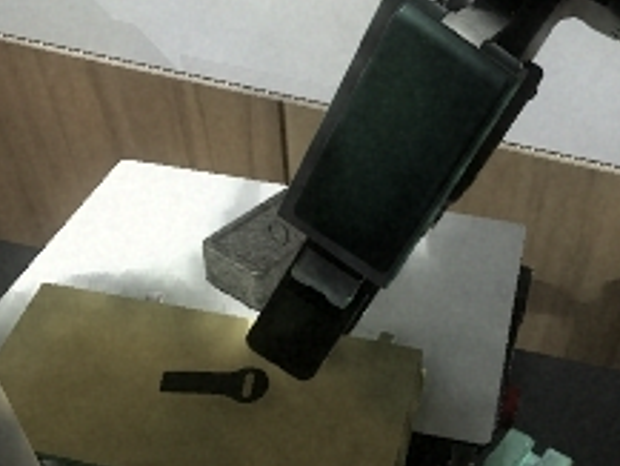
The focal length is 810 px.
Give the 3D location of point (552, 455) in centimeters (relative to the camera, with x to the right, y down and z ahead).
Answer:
(12.9, 11.8, 40.6)

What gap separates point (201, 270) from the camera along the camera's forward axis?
528mm

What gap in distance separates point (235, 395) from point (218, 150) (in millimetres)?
634

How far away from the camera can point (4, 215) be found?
125.8 cm

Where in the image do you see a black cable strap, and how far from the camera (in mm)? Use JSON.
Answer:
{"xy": [218, 378], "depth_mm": 412}

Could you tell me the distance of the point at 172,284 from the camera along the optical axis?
0.52 metres

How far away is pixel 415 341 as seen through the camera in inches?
18.49

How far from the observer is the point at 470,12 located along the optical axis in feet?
0.59

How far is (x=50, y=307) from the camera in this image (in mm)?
454

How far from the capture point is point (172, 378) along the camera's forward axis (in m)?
0.41

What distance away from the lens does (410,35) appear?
16.4cm

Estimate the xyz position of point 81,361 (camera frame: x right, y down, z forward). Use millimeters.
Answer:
(-115, 67, 427)
